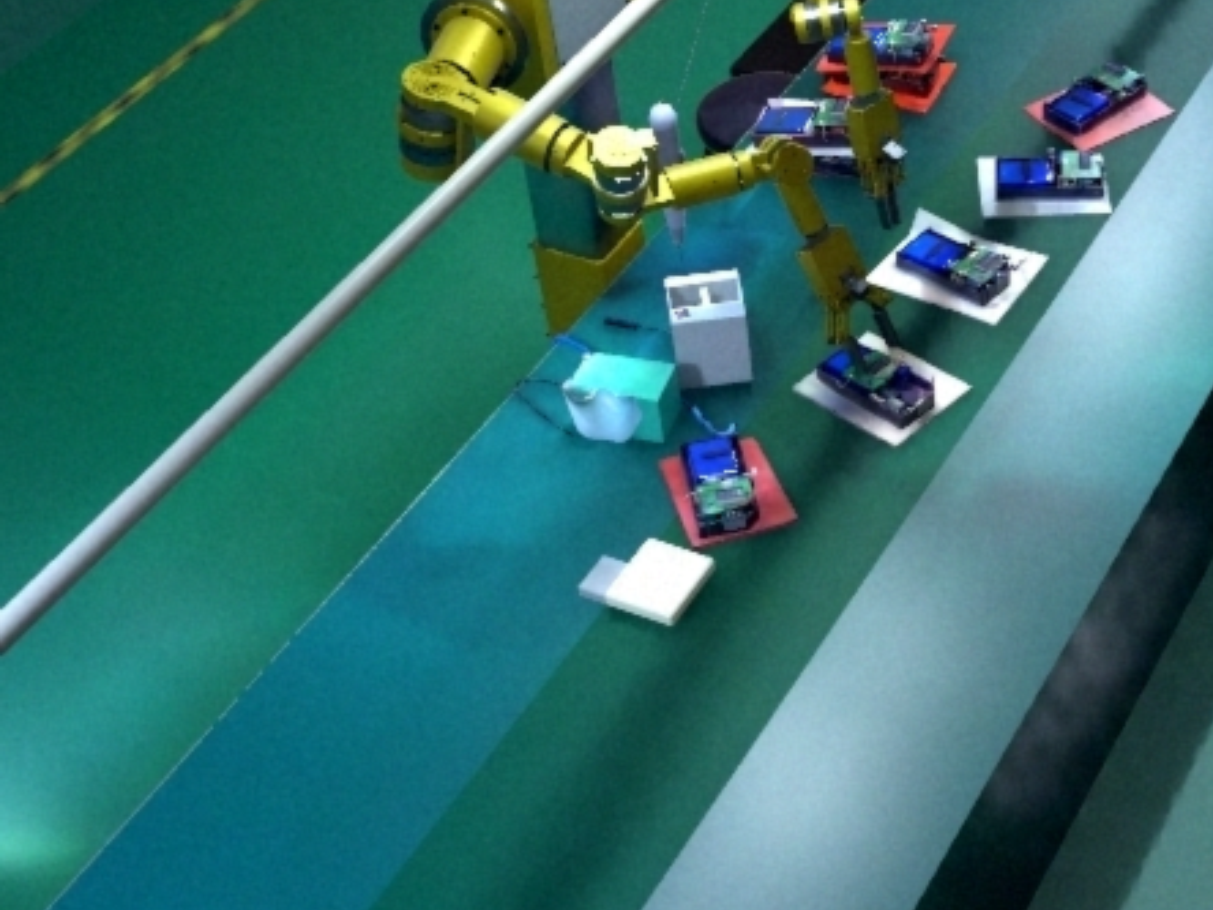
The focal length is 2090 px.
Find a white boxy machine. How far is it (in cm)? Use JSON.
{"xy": [708, 326], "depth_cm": 343.5}
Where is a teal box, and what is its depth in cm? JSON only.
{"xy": [618, 414], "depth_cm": 339.7}
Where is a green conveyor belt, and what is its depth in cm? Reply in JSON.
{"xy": [599, 763], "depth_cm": 298.7}
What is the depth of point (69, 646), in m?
4.27
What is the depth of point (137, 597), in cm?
436.2
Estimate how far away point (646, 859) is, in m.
2.87
